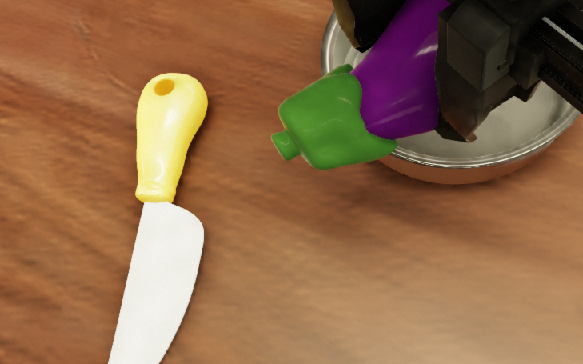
Seen from the camera, the knife located at (161, 149) lies at a depth of 8.8 inches.
The distance separating the spot at pixel (67, 168) and the knife located at (161, 149) is roughly 2.0 inches.
Looking through the camera, the spot at pixel (67, 168) is about 9.8 inches away.
